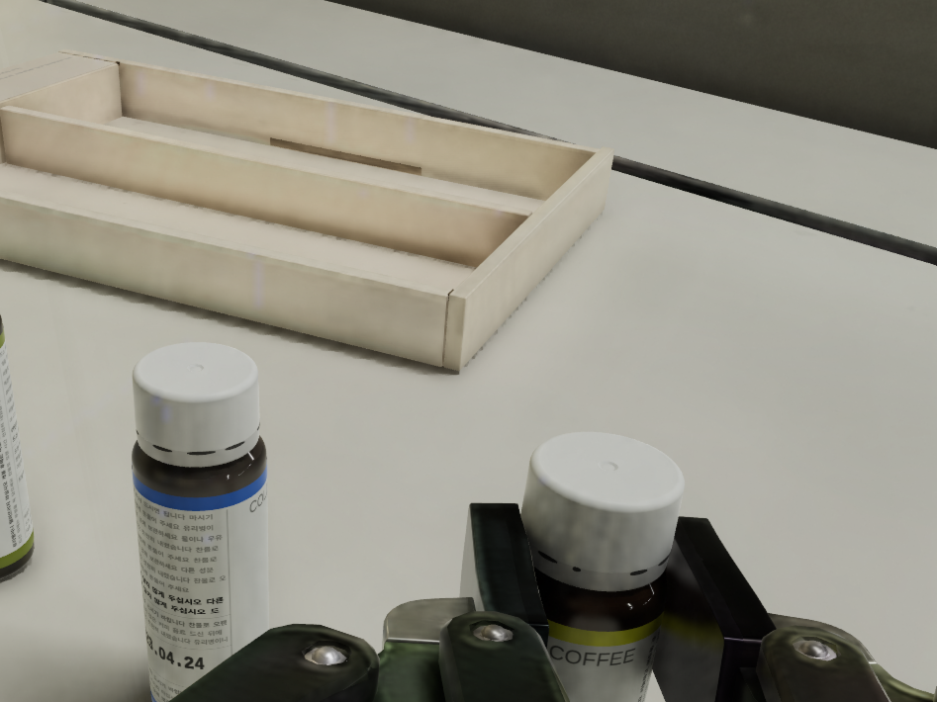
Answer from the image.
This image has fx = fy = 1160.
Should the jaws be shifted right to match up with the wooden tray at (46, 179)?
no

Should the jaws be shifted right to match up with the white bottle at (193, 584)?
no

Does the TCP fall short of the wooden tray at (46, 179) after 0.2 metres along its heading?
yes

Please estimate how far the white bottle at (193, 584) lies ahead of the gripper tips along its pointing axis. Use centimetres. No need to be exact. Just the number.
3

